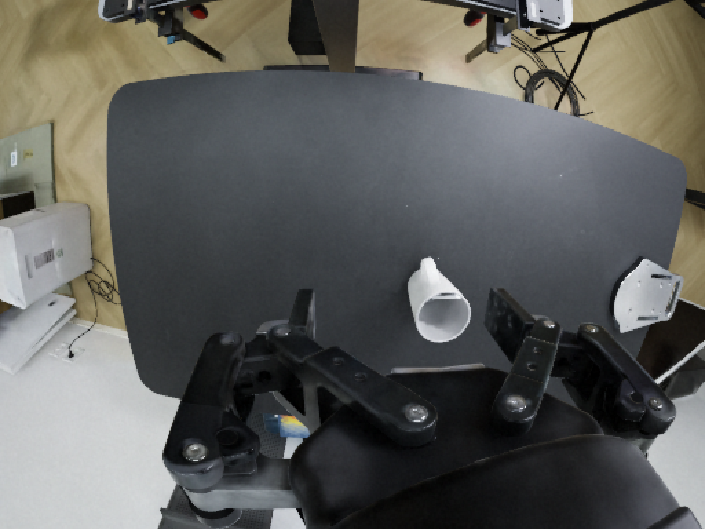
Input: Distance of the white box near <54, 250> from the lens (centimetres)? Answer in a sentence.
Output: The distance from the camera to the white box near <54, 250> is 106.2 centimetres.
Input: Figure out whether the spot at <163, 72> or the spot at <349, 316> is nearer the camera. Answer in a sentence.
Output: Of the spot at <349, 316> and the spot at <163, 72>, the lower depth value goes to the spot at <349, 316>.
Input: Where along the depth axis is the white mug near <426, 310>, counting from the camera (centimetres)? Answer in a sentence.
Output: The estimated depth of the white mug near <426, 310> from the camera is 57.9 centimetres.
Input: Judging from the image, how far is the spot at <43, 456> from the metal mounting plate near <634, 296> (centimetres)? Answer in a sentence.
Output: Going straight from the spot at <43, 456> to the metal mounting plate near <634, 296> covers 182.2 centimetres.
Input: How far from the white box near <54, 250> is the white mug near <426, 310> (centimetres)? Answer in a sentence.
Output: The white mug near <426, 310> and the white box near <54, 250> sit about 150.4 centimetres from each other.
